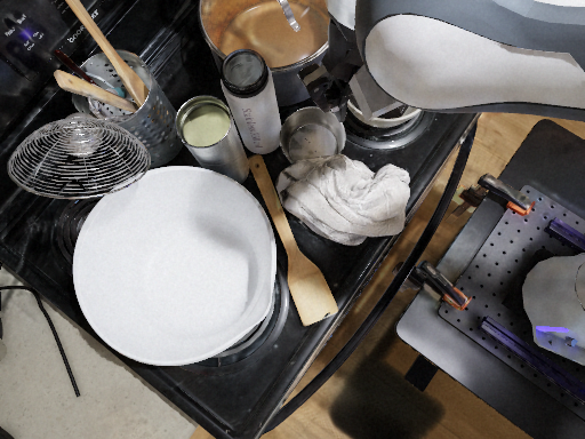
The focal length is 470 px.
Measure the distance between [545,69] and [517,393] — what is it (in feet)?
2.452

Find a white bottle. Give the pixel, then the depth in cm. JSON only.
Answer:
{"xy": [240, 78], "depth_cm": 70.3}

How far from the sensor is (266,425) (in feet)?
2.509

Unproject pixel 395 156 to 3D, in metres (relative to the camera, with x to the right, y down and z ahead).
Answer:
(0.179, -0.110, 0.818)

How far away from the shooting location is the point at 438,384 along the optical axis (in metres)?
1.561

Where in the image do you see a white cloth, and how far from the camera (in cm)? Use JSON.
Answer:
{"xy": [319, 201], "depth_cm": 72.4}

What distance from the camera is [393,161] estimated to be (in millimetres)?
816

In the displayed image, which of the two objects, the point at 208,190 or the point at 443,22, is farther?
the point at 208,190

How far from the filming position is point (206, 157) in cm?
67.1

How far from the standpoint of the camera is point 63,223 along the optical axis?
831mm

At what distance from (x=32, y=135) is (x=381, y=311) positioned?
57.6 cm

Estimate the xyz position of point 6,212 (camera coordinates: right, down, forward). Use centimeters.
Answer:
(-49.9, -1.3, 82.5)

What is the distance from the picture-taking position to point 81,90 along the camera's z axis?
1.980 ft

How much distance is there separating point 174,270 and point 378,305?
348 mm

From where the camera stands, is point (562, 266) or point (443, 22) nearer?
point (443, 22)

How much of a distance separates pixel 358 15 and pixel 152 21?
70.5 centimetres

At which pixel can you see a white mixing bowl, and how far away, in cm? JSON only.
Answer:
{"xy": [197, 249], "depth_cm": 78.1}

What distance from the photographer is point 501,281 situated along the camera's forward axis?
0.854 metres

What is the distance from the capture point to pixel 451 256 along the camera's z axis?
2.897 feet

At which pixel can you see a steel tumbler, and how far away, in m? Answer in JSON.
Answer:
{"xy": [211, 130], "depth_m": 0.747}

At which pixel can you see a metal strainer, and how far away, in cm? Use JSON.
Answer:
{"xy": [142, 145], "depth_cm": 59.3}

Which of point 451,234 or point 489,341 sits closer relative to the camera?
point 489,341
